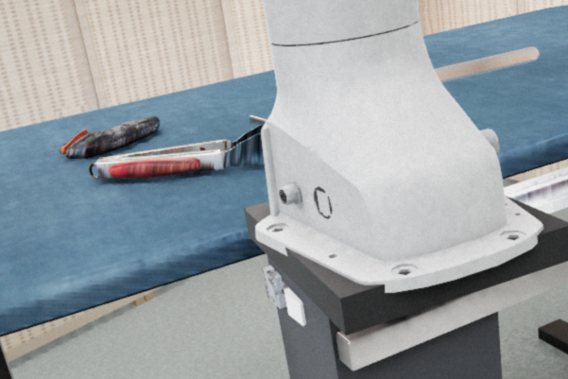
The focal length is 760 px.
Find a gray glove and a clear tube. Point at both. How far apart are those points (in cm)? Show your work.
Gray glove: pixel (79, 146), depth: about 97.6 cm
Clear tube: pixel (527, 56), depth: about 110.7 cm
Difference across the image: about 63.2 cm
Depth difference = 110.7 - 97.6 = 13.1 cm
Total distance = sqrt(difference across the image^2 + depth difference^2) = sqrt(63.2^2 + 13.1^2) = 64.5 cm
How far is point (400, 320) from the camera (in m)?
0.55
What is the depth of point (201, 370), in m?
1.90
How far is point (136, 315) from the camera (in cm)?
224.2
